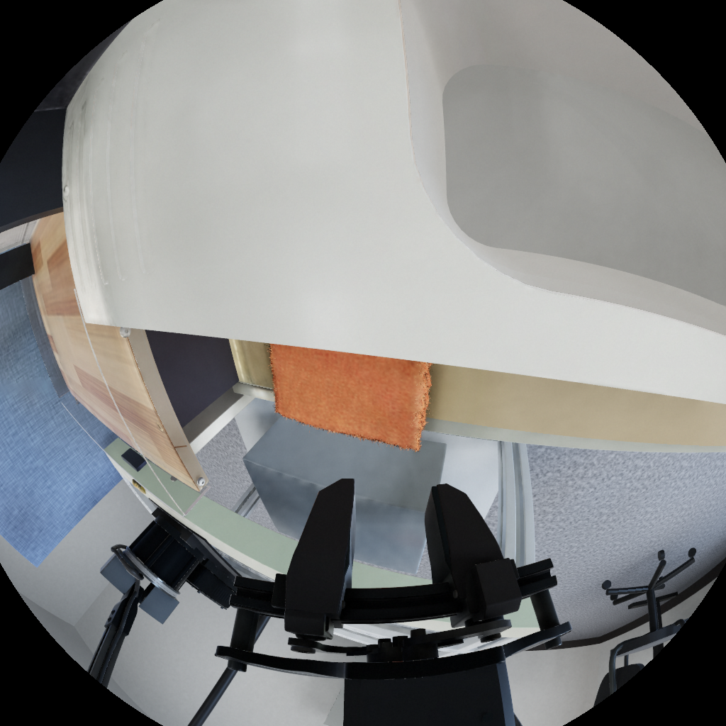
Seen from the camera, the orange cloth at pixel x=384, y=394 lies at a depth of 6.1 inches.
The picture puts point x=350, y=591 at a depth of 2.4 inches.
Of the two, point x=385, y=429 and point x=504, y=499, the farther is point x=504, y=499.
